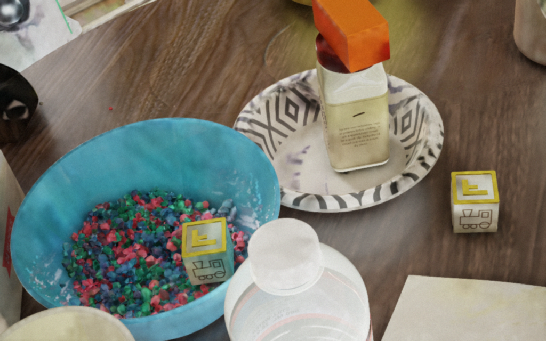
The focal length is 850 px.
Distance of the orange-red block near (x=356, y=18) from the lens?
53.4 cm

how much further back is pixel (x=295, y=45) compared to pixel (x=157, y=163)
14.1 cm

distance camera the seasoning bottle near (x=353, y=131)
60.0 cm

